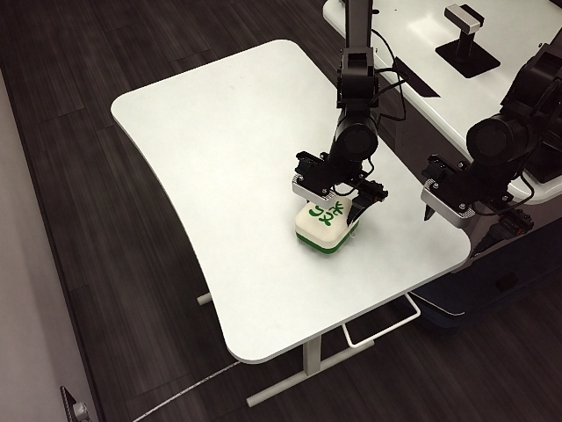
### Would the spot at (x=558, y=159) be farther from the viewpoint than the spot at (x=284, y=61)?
Nope.

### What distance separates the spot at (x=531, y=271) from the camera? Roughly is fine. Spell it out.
One hundred sixty-four centimetres.

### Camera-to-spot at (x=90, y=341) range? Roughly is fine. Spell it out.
One hundred seventy-one centimetres.

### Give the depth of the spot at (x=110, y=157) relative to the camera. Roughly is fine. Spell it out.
Two hundred fifteen centimetres.

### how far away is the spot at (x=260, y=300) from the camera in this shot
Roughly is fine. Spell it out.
One hundred two centimetres.

